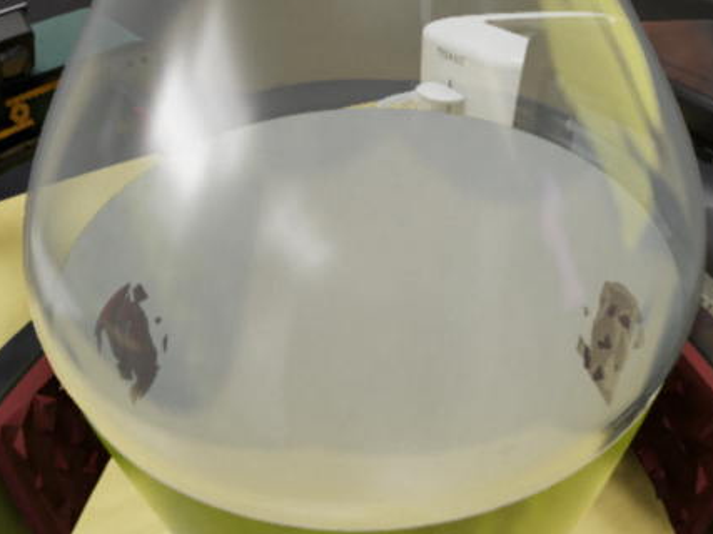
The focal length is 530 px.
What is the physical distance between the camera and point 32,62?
189 millimetres

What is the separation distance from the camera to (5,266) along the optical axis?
1.377 feet

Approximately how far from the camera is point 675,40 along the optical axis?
0.210m

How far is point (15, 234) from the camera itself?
0.461 meters

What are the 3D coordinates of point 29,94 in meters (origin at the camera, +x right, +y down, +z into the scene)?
(-0.148, -0.075, 0.197)

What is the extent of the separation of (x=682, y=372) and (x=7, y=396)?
0.214ft

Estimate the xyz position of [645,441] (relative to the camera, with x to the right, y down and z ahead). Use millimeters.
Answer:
(32, 20, 52)

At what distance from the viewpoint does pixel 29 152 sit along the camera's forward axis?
0.215 metres

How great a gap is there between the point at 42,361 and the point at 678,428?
6.5 centimetres

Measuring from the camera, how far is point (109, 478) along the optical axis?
0.261 metres

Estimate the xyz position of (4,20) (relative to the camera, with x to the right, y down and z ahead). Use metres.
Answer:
(-0.149, -0.099, 0.170)

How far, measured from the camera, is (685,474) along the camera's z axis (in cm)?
4.2

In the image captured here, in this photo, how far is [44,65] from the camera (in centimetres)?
20.6

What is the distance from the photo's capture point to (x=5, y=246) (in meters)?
0.446
